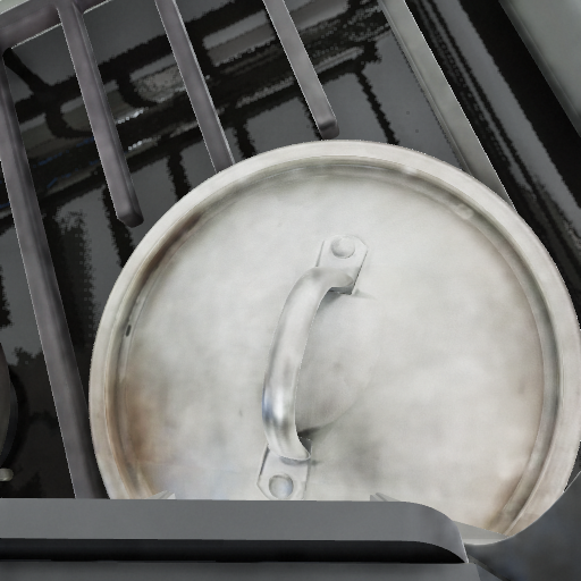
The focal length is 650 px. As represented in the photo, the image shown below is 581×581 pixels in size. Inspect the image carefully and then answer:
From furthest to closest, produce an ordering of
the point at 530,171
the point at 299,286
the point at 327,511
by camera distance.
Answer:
the point at 530,171
the point at 299,286
the point at 327,511

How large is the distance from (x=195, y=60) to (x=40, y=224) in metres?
0.111

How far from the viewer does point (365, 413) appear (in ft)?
0.778

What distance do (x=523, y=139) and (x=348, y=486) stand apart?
0.185m

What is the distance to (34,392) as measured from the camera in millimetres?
360

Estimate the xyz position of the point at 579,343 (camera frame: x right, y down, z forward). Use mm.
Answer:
(103, 19, 234)

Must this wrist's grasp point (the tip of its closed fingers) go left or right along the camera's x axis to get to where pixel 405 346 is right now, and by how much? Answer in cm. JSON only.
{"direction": "right", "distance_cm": 4.7}

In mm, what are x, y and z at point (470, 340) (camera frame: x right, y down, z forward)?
(67, 19, 242)

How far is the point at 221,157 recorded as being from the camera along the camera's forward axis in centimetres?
29.9

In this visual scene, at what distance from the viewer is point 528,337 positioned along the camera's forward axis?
244 millimetres

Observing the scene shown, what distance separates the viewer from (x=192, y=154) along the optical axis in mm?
381

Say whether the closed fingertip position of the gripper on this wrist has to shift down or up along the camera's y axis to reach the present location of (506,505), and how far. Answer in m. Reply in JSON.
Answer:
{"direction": "down", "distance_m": 0.024}

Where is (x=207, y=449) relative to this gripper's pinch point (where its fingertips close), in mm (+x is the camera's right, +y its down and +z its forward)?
(-28, 9, 93)

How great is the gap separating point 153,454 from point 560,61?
0.768 ft

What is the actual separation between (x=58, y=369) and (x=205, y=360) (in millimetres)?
75

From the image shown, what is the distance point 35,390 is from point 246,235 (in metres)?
0.167

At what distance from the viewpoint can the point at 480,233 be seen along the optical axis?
26.1 centimetres

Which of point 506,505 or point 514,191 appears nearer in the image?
point 506,505

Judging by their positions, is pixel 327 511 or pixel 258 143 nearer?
pixel 327 511

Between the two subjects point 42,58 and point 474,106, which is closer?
point 474,106

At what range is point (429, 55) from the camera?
0.949ft

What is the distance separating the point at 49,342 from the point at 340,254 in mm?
138

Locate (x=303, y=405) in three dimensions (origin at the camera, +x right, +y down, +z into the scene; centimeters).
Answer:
(0.5, 4.3, 24.2)

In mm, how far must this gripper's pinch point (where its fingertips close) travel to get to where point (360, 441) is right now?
82

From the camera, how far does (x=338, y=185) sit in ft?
0.914

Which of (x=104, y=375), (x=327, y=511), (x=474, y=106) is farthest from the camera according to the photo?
(x=474, y=106)

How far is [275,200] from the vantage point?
0.283 metres
